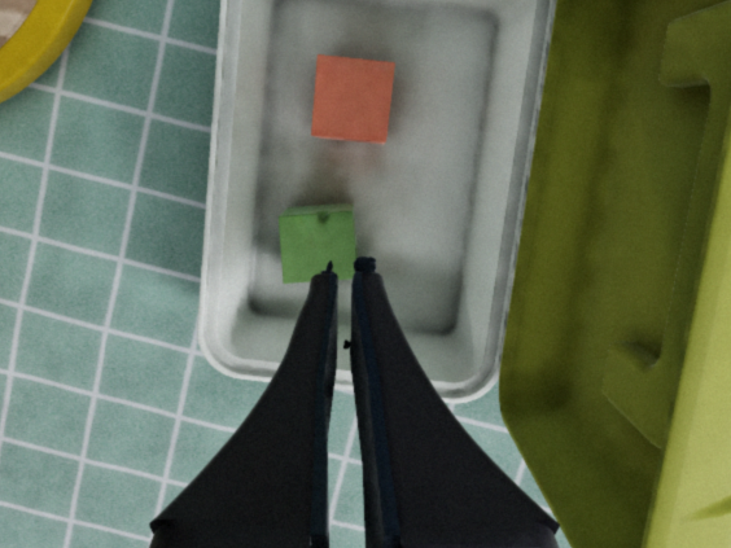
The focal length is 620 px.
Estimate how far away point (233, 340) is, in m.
0.28
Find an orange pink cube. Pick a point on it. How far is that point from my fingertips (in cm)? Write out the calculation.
Where the fingertips would meet: pixel (346, 293), depth ≈ 14.5 cm
Orange pink cube: pixel (357, 99), depth ≈ 27.0 cm
Ahead = object depth − fingertip depth = 27.0 − 14.5 = 12.5 cm
Right of the fingertips ≈ 0.7 cm
Down from the fingertips ≈ -7.3 cm
Distance = √(ahead² + right² + down²) = √(12.5² + 0.7² + (-7.3)²) = 14.5 cm
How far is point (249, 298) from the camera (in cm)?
32.0
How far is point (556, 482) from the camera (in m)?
0.20
